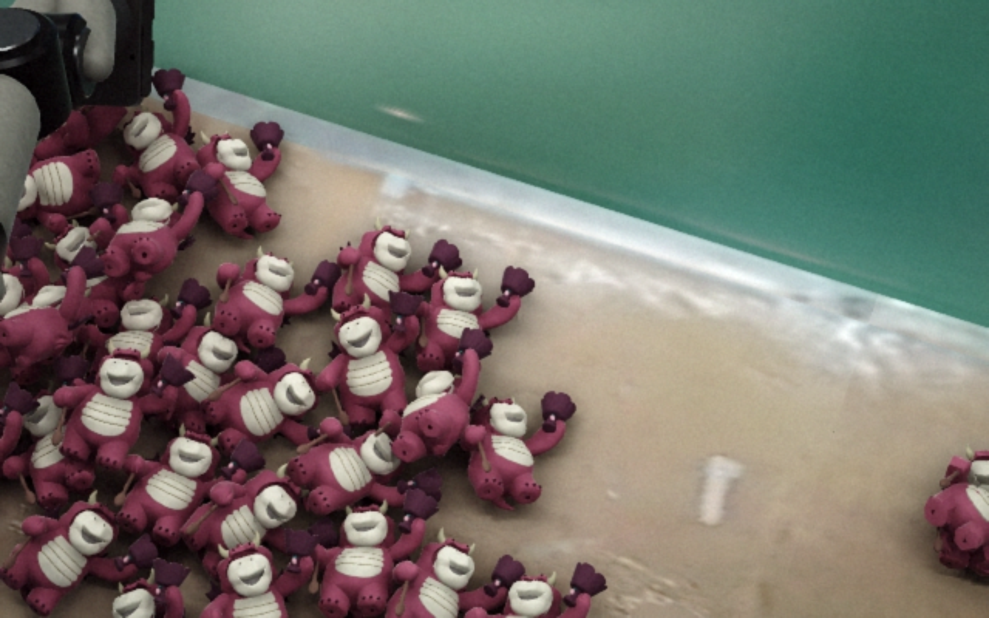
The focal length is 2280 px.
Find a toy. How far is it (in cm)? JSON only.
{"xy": [365, 340], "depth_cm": 143.1}
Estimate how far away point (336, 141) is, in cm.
155.9
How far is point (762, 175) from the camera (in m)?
1.555
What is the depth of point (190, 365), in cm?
143.1
